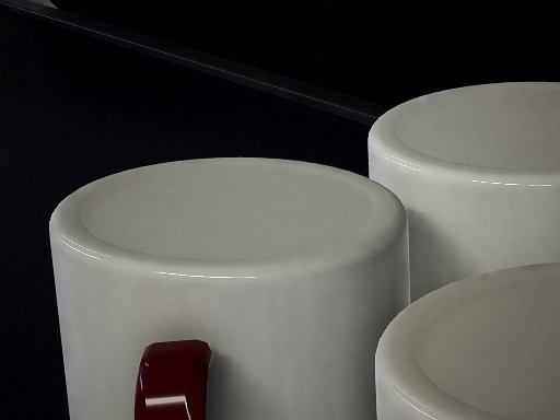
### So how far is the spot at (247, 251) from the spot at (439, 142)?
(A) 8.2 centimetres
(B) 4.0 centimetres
A

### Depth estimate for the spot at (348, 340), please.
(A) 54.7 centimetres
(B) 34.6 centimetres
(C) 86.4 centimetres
B

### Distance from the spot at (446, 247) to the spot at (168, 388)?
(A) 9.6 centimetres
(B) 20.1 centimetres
A

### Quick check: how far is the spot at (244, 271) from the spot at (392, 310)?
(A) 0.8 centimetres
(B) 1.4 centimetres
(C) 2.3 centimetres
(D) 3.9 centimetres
D

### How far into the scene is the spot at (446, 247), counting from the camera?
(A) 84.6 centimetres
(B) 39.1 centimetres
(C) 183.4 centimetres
B

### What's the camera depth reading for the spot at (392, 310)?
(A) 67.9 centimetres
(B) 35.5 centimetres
B

